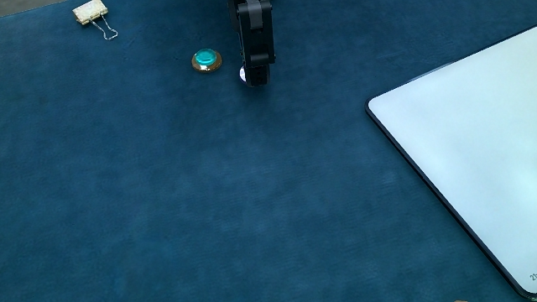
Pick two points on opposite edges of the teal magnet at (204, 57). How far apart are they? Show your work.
True size: about 2.1 cm
Edges: (195, 57), (216, 57)
Size in the image = 216 - 195 = 21 px
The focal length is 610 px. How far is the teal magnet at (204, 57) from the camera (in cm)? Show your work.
Distance = focal length * true size / size in the image = 610 * 2.1 / 21 = 61.0 cm
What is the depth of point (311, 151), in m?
0.543
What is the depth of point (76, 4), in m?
0.685
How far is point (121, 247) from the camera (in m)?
0.494
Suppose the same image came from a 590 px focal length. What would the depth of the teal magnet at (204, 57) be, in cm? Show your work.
Distance = focal length * true size / size in the image = 590 * 2.1 / 21 = 59.0 cm
